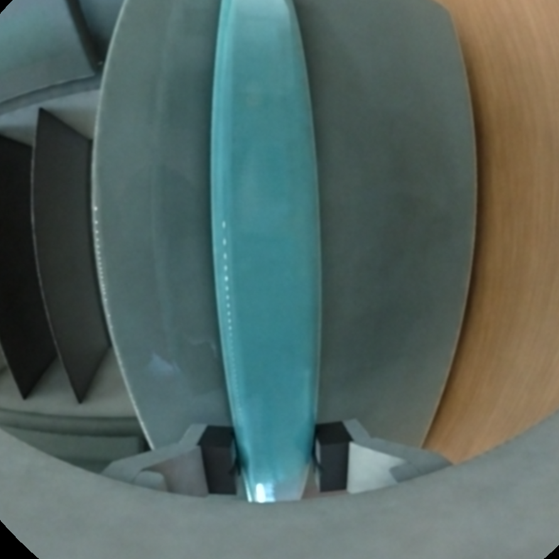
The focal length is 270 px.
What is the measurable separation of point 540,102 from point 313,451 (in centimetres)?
19.8

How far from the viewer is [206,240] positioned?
77 millimetres

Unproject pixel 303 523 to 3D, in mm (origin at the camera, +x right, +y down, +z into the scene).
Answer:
(3, 31, 24)

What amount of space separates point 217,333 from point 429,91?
0.137 m

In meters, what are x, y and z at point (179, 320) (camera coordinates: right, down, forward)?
(-0.032, 0.013, 0.080)

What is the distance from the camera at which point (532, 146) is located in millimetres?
84

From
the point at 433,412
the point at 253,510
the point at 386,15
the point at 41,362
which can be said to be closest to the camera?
the point at 253,510

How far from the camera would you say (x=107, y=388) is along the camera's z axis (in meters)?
0.286

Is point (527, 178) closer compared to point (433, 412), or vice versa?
point (527, 178)

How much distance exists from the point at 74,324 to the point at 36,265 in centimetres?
14.5

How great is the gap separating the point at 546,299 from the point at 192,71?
0.190 m

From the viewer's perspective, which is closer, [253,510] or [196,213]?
[253,510]

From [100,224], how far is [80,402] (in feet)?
1.041

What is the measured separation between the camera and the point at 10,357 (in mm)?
207

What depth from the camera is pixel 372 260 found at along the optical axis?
0.097 metres

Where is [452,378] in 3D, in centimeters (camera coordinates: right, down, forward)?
(12.9, 7.7, 16.2)

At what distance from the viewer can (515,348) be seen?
11.1 cm

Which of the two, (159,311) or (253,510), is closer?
(253,510)

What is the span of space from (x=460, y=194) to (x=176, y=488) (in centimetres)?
15.9

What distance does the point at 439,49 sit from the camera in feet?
0.270

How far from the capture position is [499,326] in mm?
124

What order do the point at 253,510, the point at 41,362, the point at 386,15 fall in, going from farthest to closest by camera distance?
the point at 41,362 > the point at 386,15 > the point at 253,510

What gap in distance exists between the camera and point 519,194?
0.331 ft
